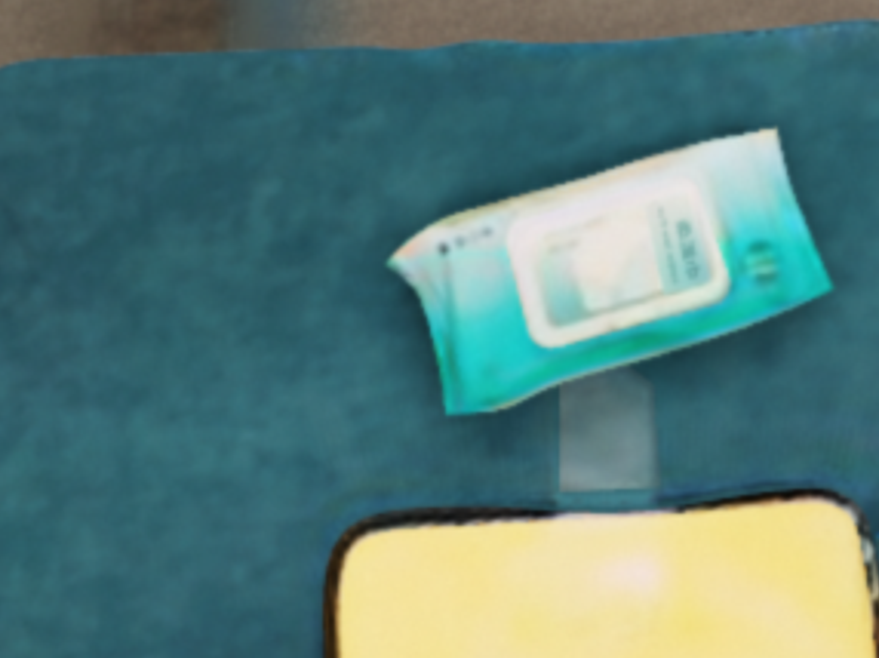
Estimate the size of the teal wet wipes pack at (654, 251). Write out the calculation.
Physical size ≈ 20.5 cm
Edges: (430, 327), (798, 203)
Size in the image = √((798 − 430)² + (327 − 203)²) = 388 px
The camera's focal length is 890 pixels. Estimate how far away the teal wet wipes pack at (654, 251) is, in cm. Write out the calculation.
Distance from the camera = focal length × physical size / size in the image = 890 × 20.5 / 388 = 47.0 cm
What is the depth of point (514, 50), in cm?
49.3
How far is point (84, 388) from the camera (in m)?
0.482
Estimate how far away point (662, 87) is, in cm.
49.2
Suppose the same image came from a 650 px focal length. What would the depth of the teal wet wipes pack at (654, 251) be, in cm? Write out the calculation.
Distance from the camera = focal length × physical size / size in the image = 650 × 20.5 / 388 = 34.3 cm
